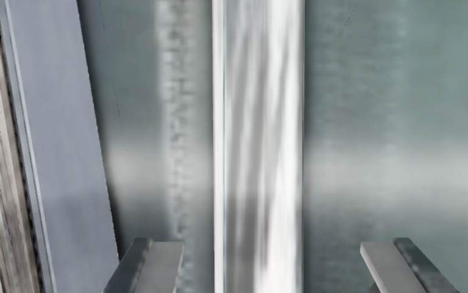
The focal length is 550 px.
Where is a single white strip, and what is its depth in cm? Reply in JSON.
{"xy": [263, 61], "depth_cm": 18.2}
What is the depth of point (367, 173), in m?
0.197
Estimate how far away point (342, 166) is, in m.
0.197
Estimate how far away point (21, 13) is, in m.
0.173
